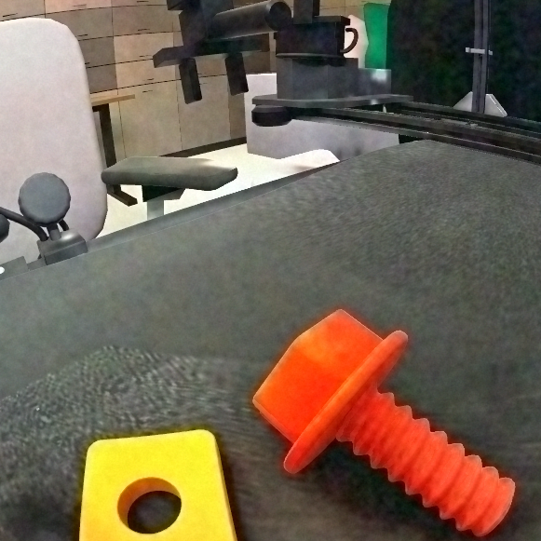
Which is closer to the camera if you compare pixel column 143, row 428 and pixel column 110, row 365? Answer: Pixel column 143, row 428
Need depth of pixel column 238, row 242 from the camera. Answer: 0.176 m
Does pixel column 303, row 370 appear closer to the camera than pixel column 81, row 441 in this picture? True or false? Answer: True
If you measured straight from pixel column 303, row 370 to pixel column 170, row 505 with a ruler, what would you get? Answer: 0.042 m
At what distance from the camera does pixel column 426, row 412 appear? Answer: 0.087 m
